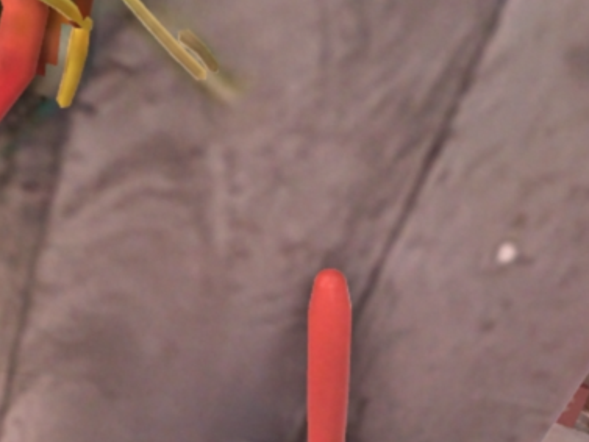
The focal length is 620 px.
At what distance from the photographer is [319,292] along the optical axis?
110 mm

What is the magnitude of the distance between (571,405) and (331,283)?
1013 mm

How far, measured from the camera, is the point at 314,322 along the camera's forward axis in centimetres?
11.2

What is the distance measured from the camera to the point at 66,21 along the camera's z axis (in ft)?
0.33

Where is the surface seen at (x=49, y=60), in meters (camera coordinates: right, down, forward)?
(-0.039, -0.026, 0.102)

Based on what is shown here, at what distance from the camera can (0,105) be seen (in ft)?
0.33

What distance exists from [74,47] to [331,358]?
0.07 metres

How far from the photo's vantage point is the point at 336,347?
0.370ft

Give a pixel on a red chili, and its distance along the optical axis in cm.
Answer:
(331, 356), 11.3 cm

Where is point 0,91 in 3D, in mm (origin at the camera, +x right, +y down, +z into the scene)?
(-46, -20, 99)

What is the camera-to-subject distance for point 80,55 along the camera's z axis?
100 millimetres

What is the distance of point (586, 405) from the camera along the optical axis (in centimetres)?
99.5

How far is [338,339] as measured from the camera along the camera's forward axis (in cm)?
11.2

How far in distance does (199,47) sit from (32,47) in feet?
0.08

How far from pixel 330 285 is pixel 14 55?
0.203 ft
